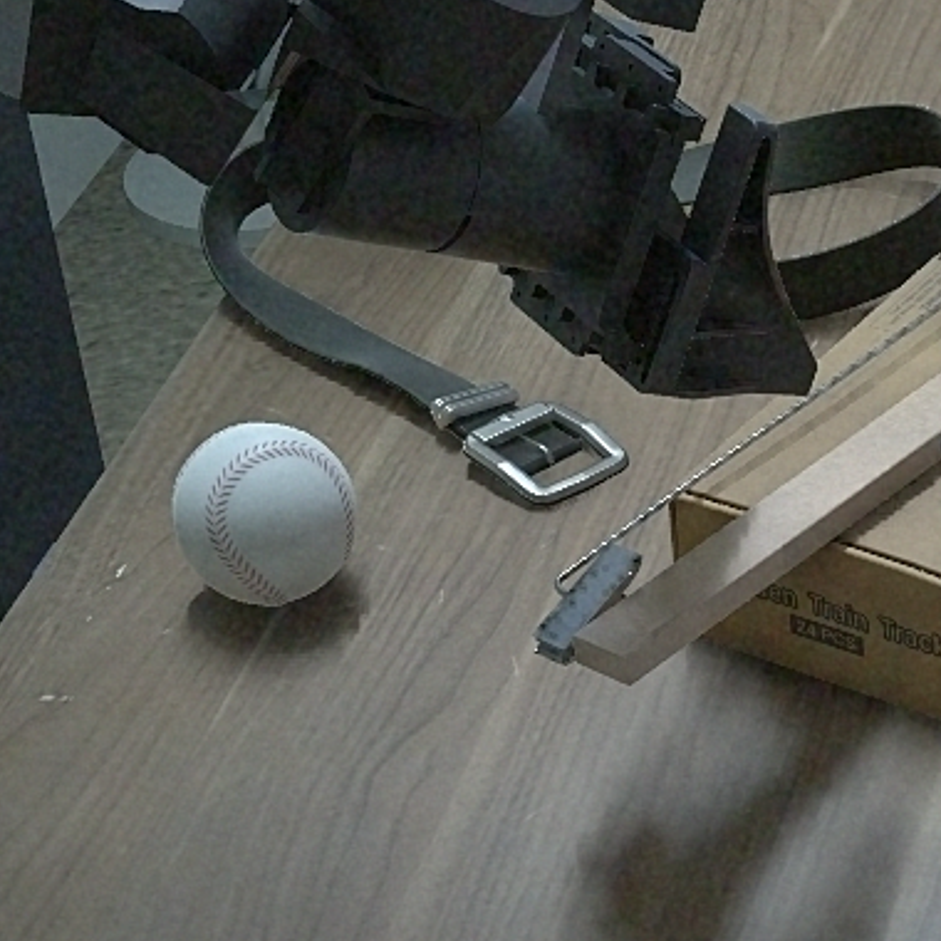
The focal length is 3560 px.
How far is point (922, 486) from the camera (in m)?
1.339
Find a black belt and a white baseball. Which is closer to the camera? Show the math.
Black belt: pixel (224, 211), depth ≈ 162.9 cm
White baseball: pixel (295, 516), depth ≈ 136.7 cm
Depths: 136.7 < 162.9
Closer: white baseball
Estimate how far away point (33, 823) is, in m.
1.305
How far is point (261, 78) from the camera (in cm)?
113.2
